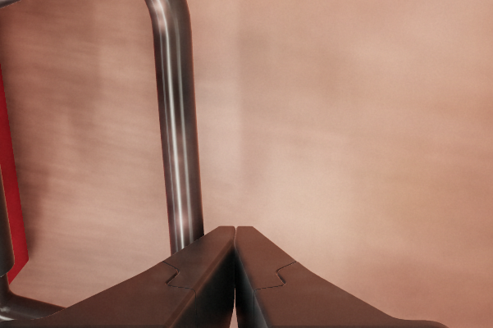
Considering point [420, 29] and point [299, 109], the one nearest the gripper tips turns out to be point [299, 109].
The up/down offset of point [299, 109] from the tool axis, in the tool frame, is 2 cm up.
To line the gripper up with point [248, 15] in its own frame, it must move 5 cm up.
